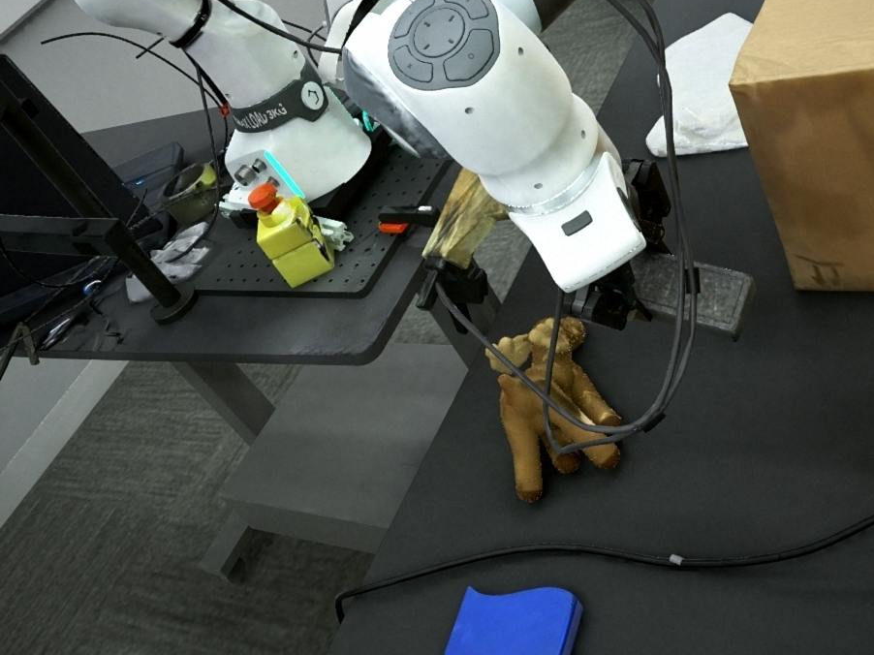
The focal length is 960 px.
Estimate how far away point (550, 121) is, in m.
0.575
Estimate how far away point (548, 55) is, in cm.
57.5
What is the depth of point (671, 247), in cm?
112.5
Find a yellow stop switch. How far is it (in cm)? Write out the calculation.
Location: (278, 231)
Edges: (256, 188), (319, 275)
Span in the image = √((319 - 256)² + (275 - 188)²) = 107 px
Real span ≈ 12.8 cm
Distance = focal length × real span / span in the image = 960 × 12.8 / 107 = 114.8 cm
